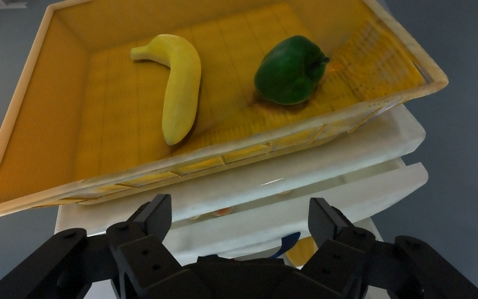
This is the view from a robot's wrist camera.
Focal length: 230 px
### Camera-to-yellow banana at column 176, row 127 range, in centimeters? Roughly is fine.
24

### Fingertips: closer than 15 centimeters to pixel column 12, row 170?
No.

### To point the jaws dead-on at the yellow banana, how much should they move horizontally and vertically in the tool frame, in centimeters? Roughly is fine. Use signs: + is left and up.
7, 4

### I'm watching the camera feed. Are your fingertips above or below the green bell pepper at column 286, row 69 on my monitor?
Below.

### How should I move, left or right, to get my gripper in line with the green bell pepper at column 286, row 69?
right

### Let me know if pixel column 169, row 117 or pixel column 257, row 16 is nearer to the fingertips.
pixel column 169, row 117

